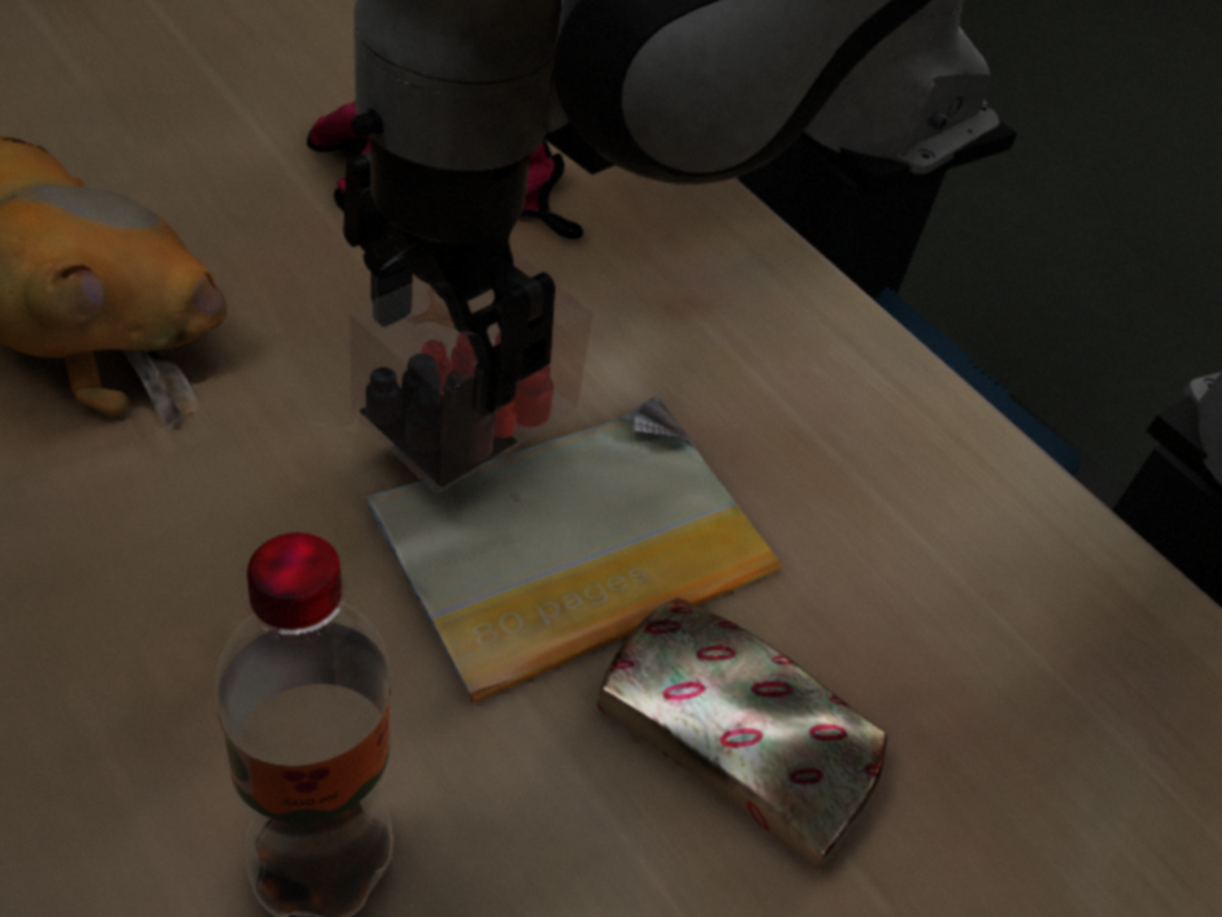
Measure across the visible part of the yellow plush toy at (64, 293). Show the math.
Actual span ≈ 10.9 cm
Edges: (29, 355), (121, 195)
Span in pixels = sqrt((121 - 29)^2 + (355 - 195)^2) = 185 px
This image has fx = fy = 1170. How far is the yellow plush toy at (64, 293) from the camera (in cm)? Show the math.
Distance = focal length * actual span / span in pixels = 1170 * 10.9 / 185 = 68.9 cm
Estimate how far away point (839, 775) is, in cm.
61.3
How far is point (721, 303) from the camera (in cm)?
91.4
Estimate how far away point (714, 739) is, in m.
0.614
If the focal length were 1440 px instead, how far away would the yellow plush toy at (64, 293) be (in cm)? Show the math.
Distance = focal length * actual span / span in pixels = 1440 * 10.9 / 185 = 84.8 cm
